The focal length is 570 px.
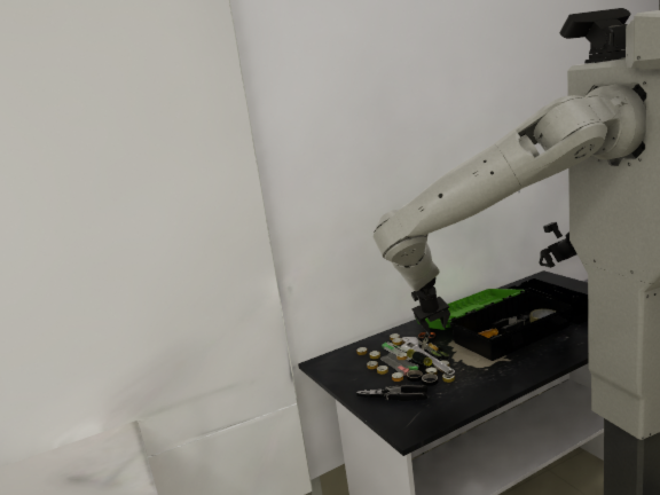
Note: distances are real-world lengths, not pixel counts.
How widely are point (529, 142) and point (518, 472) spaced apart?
122.3cm

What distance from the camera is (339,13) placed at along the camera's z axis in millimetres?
1784

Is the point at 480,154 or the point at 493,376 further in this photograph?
the point at 493,376

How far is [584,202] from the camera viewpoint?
1.36 meters

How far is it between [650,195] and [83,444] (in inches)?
63.09

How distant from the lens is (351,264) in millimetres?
1984

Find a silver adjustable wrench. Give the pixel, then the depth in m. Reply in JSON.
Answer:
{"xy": [414, 344], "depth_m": 1.929}

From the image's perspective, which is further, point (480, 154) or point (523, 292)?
point (523, 292)

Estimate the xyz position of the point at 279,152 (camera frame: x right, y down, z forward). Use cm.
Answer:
(-16.0, -29.6, 177.0)

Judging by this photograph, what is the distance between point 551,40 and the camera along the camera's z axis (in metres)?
2.26

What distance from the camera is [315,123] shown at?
5.951 feet

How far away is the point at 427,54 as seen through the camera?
1979mm

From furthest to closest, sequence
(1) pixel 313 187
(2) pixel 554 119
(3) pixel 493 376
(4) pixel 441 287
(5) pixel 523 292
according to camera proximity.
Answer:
1. (4) pixel 441 287
2. (5) pixel 523 292
3. (1) pixel 313 187
4. (3) pixel 493 376
5. (2) pixel 554 119

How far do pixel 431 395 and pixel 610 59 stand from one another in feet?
3.25

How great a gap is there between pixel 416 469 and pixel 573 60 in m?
1.73

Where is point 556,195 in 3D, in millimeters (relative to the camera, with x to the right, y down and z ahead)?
(971, -224, 2442)

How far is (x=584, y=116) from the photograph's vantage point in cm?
112.9

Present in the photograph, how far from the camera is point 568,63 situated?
233.0 centimetres
